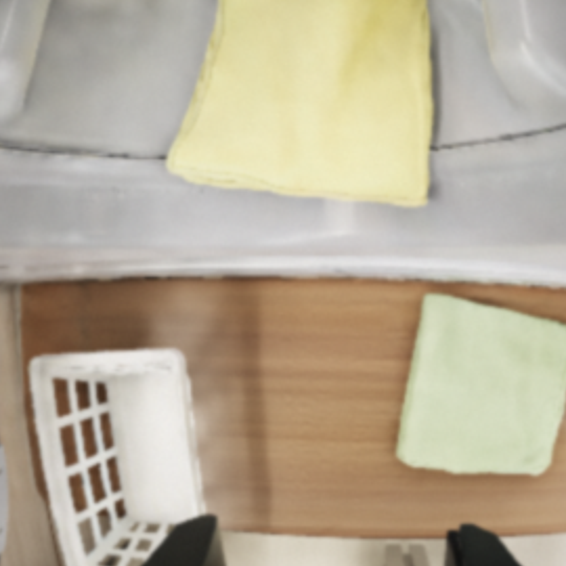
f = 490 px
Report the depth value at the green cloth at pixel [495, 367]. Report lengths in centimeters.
27.4 centimeters

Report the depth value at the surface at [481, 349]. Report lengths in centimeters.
27.7 centimeters

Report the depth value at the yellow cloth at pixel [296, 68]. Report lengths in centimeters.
17.6 centimeters

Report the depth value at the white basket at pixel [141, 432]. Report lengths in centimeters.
31.3 centimeters

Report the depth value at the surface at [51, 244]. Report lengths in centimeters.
19.6 centimeters

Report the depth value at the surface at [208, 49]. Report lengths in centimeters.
19.5 centimeters

